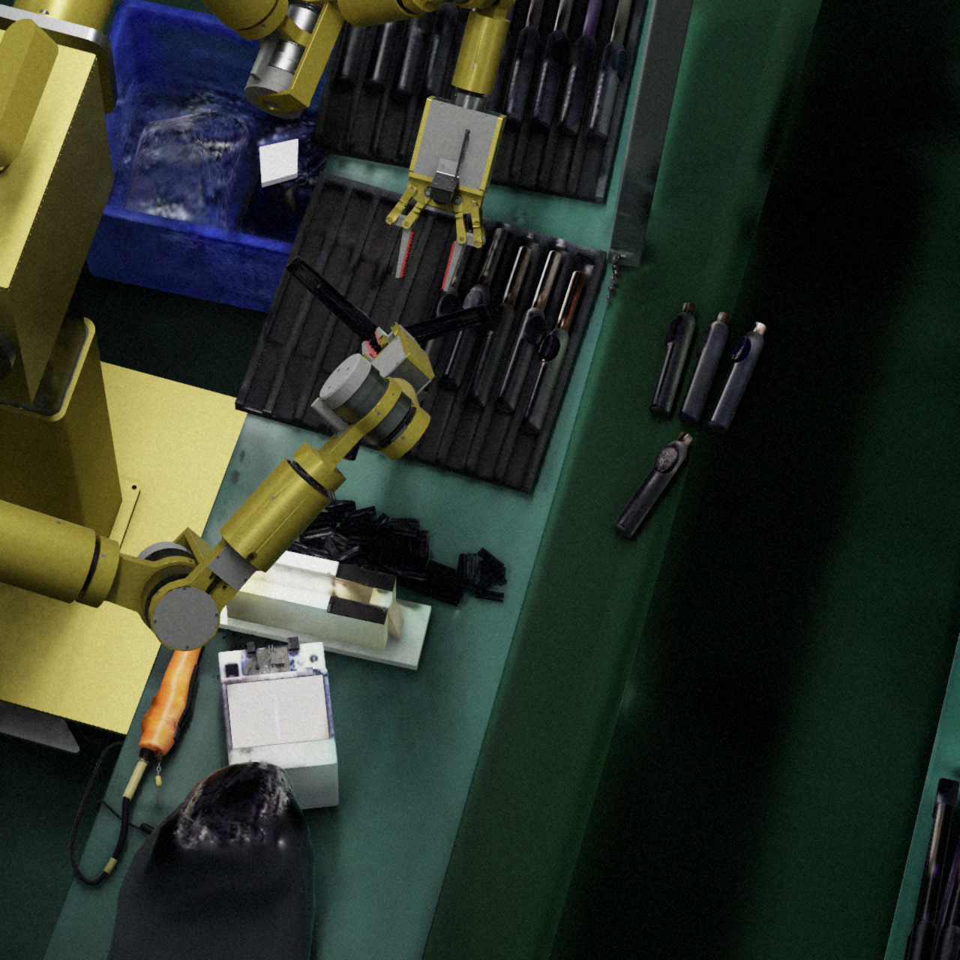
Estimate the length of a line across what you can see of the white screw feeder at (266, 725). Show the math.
True size ≈ 12.1 cm
Endpoints: (225, 730), (332, 719)
Size in pixels = √((332 - 225)² + (730 - 719)²) = 108 px
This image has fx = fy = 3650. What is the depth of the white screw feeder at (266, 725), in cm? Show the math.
Depth = focal length × true size / size in pixels = 3650 × 12.1 / 108 = 408.9 cm
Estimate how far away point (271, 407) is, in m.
4.39
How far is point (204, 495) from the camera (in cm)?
486.3
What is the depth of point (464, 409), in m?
4.40
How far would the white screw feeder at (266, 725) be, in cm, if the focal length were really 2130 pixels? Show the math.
Depth = focal length × true size / size in pixels = 2130 × 12.1 / 108 = 238.6 cm
